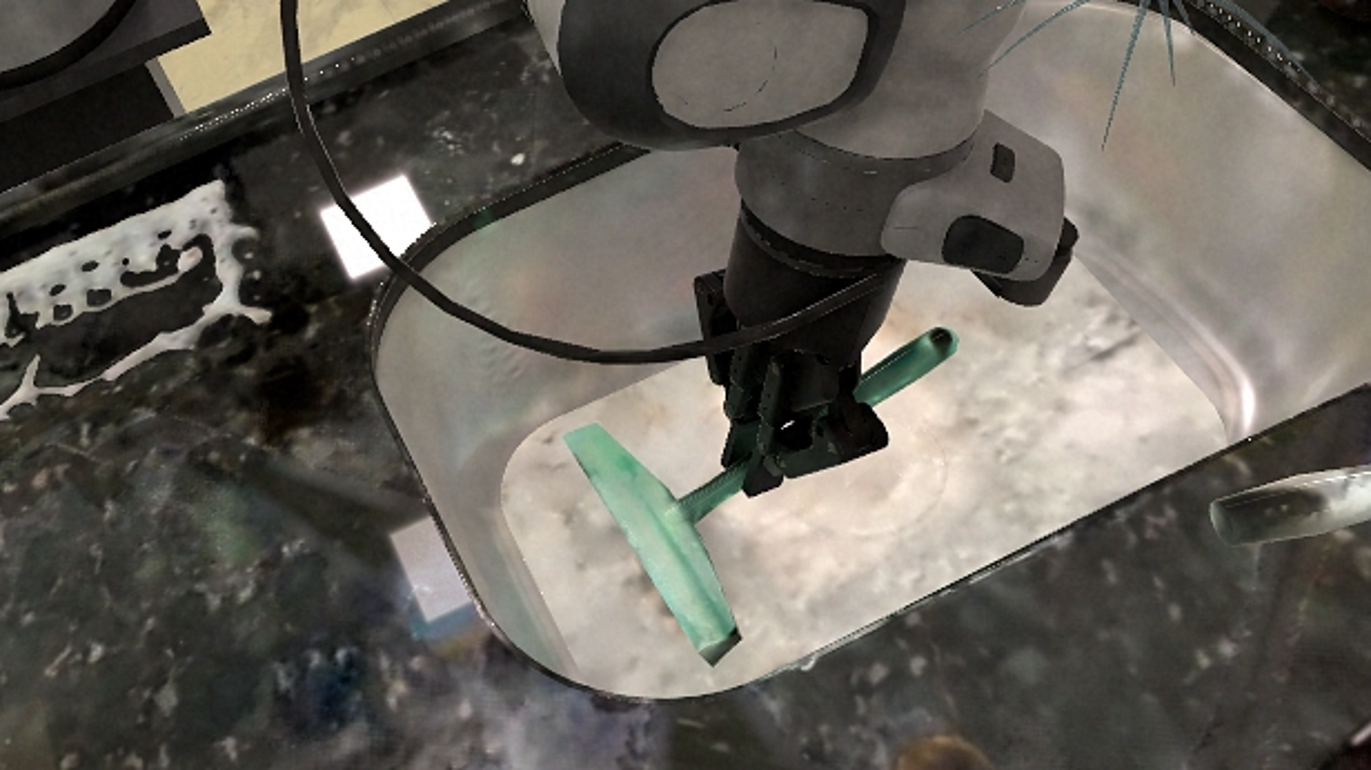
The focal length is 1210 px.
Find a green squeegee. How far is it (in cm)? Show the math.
Pixel: (688, 590)
Endpoints: (634, 553), (741, 486)
Span in the image = sqrt((741 - 634)^2 + (553 - 486)^2) = 126 px
Actual span: about 6.7 cm
Depth = focal length * actual span / span in the image = 1210 * 6.7 / 126 = 64.3 cm
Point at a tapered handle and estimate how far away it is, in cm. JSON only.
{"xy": [1256, 521], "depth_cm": 28.3}
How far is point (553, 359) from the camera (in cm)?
72.8
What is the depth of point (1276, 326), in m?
0.658
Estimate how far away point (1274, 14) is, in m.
0.596
